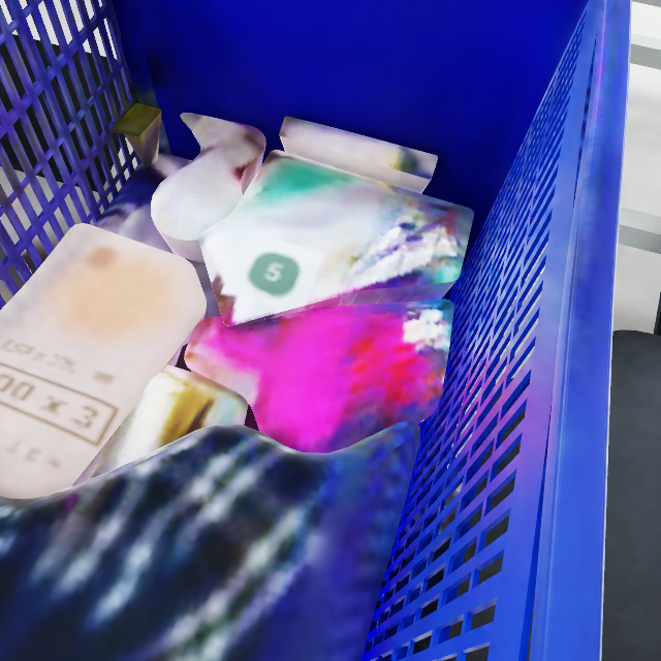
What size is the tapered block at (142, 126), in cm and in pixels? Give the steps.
True span ≈ 4.2 cm
Opposite edges: (129, 110), (158, 145)
Apparent span = sqrt((158 - 129)^2 + (145 - 110)^2) = 45 px
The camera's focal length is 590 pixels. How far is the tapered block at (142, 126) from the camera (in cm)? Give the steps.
Distance = focal length * true span / apparent span = 590 * 4.2 / 45 = 55.1 cm
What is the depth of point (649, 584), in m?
0.448
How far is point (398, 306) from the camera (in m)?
0.484
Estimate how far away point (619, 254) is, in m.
1.037
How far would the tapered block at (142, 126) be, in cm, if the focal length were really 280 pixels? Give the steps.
Distance = focal length * true span / apparent span = 280 * 4.2 / 45 = 26.1 cm
